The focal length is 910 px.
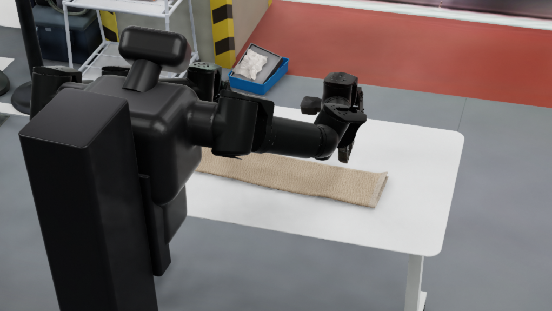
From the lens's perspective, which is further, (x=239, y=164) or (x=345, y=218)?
(x=239, y=164)

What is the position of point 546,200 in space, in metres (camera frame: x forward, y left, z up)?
(3.842, -1.147, -0.190)

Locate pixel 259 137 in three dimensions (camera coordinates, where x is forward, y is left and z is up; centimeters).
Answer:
(201.0, 3.7, 4.0)

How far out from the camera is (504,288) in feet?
11.229

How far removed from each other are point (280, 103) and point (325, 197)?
1.933 metres

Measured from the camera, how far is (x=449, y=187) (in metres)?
2.649

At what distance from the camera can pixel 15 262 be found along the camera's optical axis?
362.2 centimetres

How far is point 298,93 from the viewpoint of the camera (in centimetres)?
458.8

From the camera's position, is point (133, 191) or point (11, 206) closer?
point (133, 191)

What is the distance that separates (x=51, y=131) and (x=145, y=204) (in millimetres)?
314

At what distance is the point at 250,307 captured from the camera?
11.095 feet

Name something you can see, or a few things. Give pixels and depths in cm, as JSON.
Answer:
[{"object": "rack", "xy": [161, 4], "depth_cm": 437.2}, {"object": "crumpled paper", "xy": [250, 66], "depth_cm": 461.4}, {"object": "blue bin", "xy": [236, 84], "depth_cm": 461.3}]

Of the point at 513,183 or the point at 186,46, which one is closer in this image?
the point at 186,46

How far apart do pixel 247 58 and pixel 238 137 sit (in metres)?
2.703

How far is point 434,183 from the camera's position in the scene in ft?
8.758

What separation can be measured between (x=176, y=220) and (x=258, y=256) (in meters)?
1.521

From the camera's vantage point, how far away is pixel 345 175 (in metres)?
2.687

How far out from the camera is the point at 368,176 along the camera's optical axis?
267.6 cm
